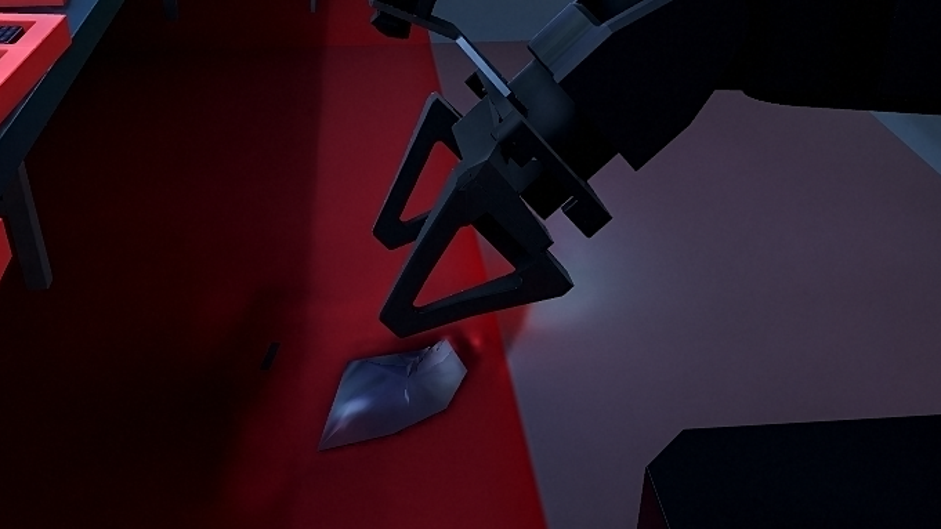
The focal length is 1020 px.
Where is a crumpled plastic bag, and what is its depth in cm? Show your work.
Location: (394, 387)
Endpoints: (331, 406), (464, 376)
Span in pixels = √((464 - 331)² + (406 - 376)²) = 136 px
Real span ≈ 22.9 cm
Depth = focal length × real span / span in pixels = 1020 × 22.9 / 136 = 171.8 cm
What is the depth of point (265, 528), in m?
1.402
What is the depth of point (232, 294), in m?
1.898
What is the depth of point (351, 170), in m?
2.346
